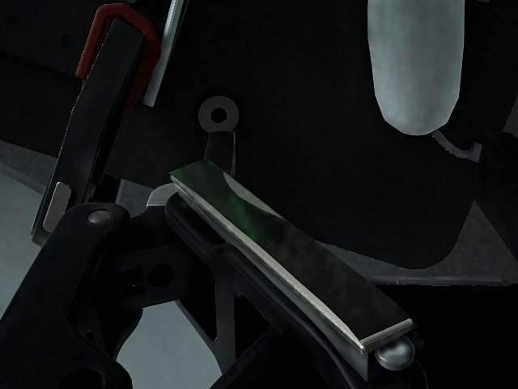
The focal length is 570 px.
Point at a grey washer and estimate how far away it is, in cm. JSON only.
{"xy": [216, 100], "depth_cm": 27.7}
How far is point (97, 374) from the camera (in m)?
0.078
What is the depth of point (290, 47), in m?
0.276
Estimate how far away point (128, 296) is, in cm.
11.9
